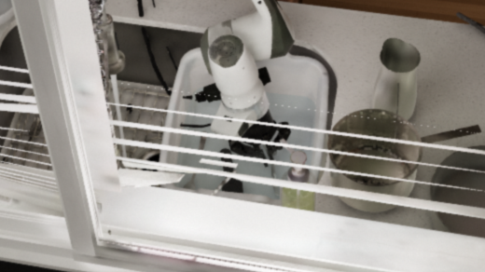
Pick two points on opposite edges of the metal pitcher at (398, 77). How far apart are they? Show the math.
True size ≈ 7.3 cm
Edge pixels: (377, 74), (416, 81)
Size in the image = √((416 - 377)² + (81 - 74)²) = 40 px
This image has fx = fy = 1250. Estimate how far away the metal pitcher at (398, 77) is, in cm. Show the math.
Depth = focal length · true size / size in the image = 1250 · 7.3 / 40 = 228.1 cm
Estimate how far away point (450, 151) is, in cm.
238.0
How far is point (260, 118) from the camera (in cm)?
247.9
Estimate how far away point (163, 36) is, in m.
2.66
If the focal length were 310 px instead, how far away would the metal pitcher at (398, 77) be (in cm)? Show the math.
Depth = focal length · true size / size in the image = 310 · 7.3 / 40 = 56.6 cm
